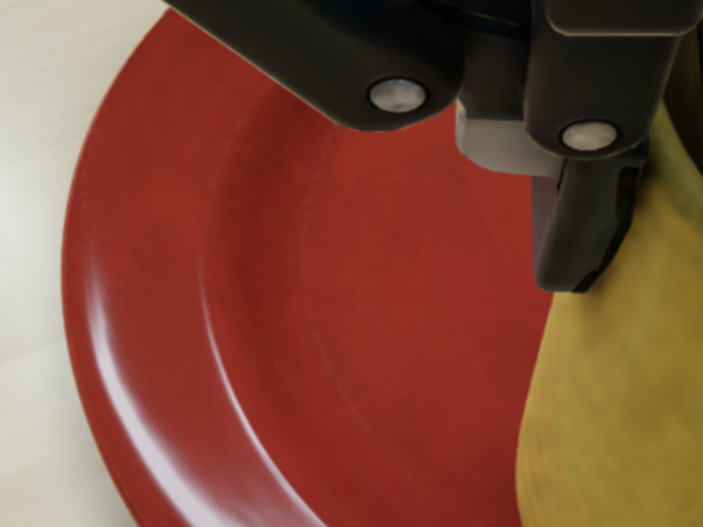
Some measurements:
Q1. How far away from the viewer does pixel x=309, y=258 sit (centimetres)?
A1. roughly 30 cm

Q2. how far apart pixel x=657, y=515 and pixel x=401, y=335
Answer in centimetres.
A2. roughly 13 cm

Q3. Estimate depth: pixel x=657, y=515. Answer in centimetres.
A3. roughly 16 cm

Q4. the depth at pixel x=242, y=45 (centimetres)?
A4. roughly 11 cm

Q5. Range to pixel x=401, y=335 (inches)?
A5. roughly 11 in

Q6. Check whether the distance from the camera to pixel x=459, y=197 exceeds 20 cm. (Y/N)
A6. Y

